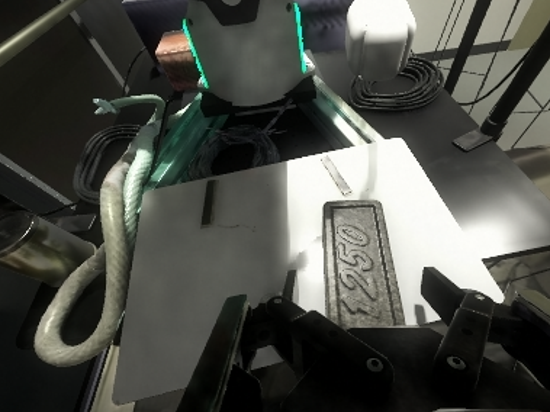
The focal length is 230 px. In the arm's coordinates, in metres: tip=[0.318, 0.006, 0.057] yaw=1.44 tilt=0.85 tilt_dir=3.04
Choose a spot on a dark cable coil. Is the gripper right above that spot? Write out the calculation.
Dark cable coil: at (266, 155)
Going straight down, the gripper lands at: (353, 280)
Offset right in the picture ≈ -0.097 m
Offset up in the picture ≈ 0.195 m
Picture right, in the arm's axes = (cos(yaw), sin(yaw)) = (cos(1.44), sin(1.44)) = (0.130, 0.991)
Picture up, in the arm's axes = (-sin(yaw), cos(yaw)) = (-0.991, 0.130)
Move = offset right × picture right + offset up × picture up = -0.097 × (0.130, 0.991) + 0.195 × (-0.991, 0.130) = (-0.206, -0.071) m
New position = tip + move = (0.318, 0.006) + (-0.206, -0.071) = (0.112, -0.065) m
Distance to move = √((-0.206)² + (-0.071)²) = 0.218 m
Lined up (within 0.02 m)? 0.218 ≥ 0.02, so no
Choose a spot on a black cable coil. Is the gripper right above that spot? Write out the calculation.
Black cable coil: at (404, 99)
Going straight down, the gripper lands at: (353, 280)
Offset right in the picture ≈ 0.123 m
Offset up in the picture ≈ 0.333 m
Picture right, in the arm's axes = (cos(yaw), sin(yaw)) = (cos(1.44), sin(1.44)) = (0.130, 0.991)
Picture up, in the arm's axes = (-sin(yaw), cos(yaw)) = (-0.991, 0.130)
Move = offset right × picture right + offset up × picture up = 0.123 × (0.130, 0.991) + 0.333 × (-0.991, 0.130) = (-0.314, 0.165) m
New position = tip + move = (0.318, 0.006) + (-0.314, 0.165) = (0.004, 0.171) m
Distance to move = √((-0.314)² + 0.165²) = 0.355 m
Lined up (within 0.02 m)? 0.355 ≥ 0.02, so no
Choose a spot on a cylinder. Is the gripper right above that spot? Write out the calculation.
Cylinder: at (44, 258)
Going straight down, the gripper lands at: (353, 280)
Offset right in the picture ≈ -0.312 m
Offset up in the picture ≈ 0.039 m
Picture right, in the arm's axes = (cos(yaw), sin(yaw)) = (cos(1.44), sin(1.44)) = (0.130, 0.991)
Picture up, in the arm's axes = (-sin(yaw), cos(yaw)) = (-0.991, 0.130)
Move = offset right × picture right + offset up × picture up = -0.312 × (0.130, 0.991) + 0.039 × (-0.991, 0.130) = (-0.079, -0.304) m
New position = tip + move = (0.318, 0.006) + (-0.079, -0.304) = (0.239, -0.298) m
Distance to move = √((-0.079)² + (-0.304)²) = 0.314 m
Lined up (within 0.02 m)? 0.314 ≥ 0.02, so no
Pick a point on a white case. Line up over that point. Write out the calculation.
White case: at (389, 18)
Going straight down, the gripper lands at: (353, 280)
Offset right in the picture ≈ 0.093 m
Offset up in the picture ≈ 0.411 m
Picture right, in the arm's axes = (cos(yaw), sin(yaw)) = (cos(1.44), sin(1.44)) = (0.130, 0.991)
Picture up, in the arm's axes = (-sin(yaw), cos(yaw)) = (-0.991, 0.130)
Move = offset right × picture right + offset up × picture up = 0.093 × (0.130, 0.991) + 0.411 × (-0.991, 0.130) = (-0.395, 0.146) m
New position = tip + move = (0.318, 0.006) + (-0.395, 0.146) = (-0.077, 0.152) m
Distance to move = √((-0.395)² + 0.146²) = 0.421 m
Lined up to begin with (within 0.02 m)? 0.421 ≥ 0.02, so no
